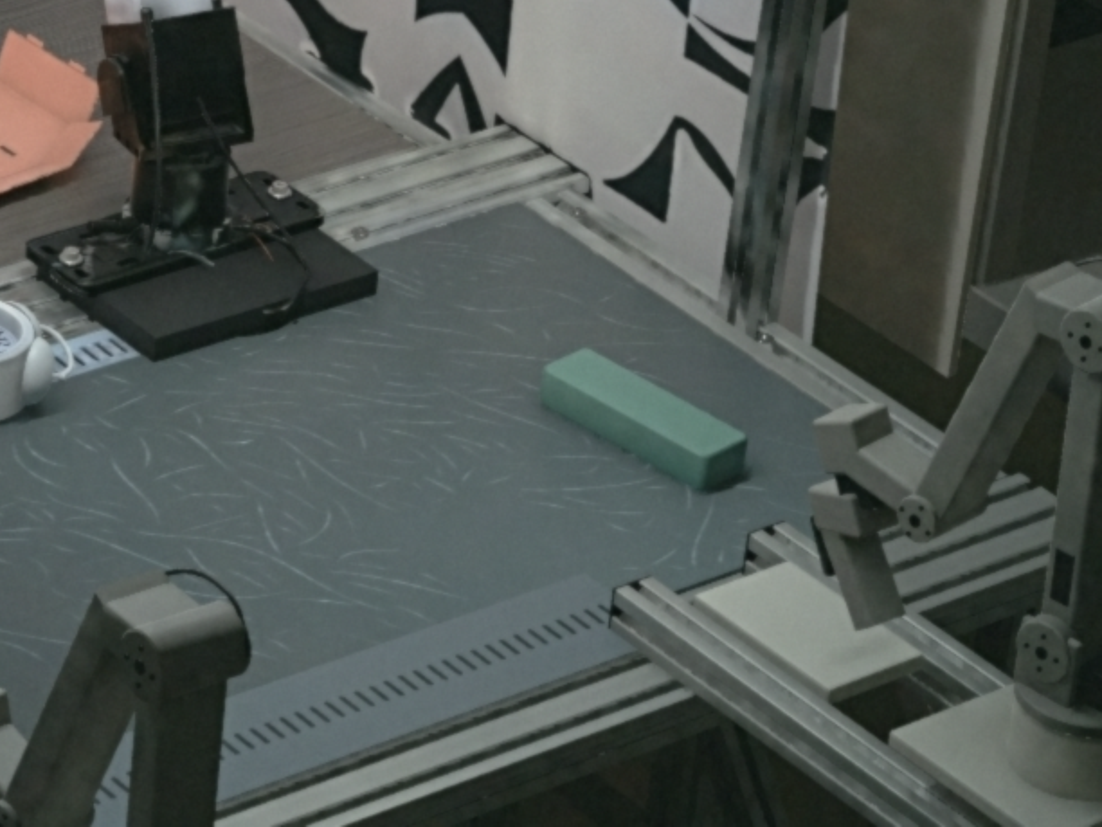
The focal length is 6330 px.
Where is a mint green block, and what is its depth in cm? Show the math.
Position in the image: (674, 426)
Edge pixels: (545, 365), (739, 472)
Apparent size = √((739 - 545)² + (472 - 365)²) = 222 px
Physical size ≈ 14.5 cm
Distance from the camera = focal length × physical size / apparent size = 6330 × 14.5 / 222 = 413.4 cm
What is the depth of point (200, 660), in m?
3.06
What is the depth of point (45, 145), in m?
4.25
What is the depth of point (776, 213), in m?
4.10
